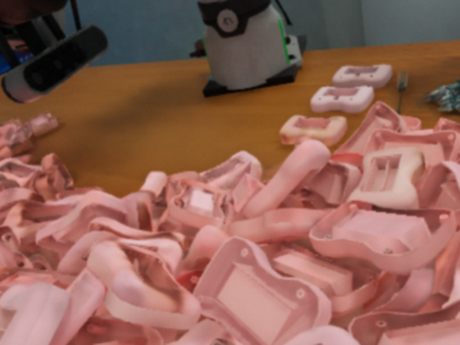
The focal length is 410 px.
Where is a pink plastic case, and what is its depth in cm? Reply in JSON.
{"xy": [358, 102], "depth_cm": 56.5}
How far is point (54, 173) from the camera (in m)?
0.536
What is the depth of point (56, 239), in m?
0.370
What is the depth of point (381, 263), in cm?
23.1
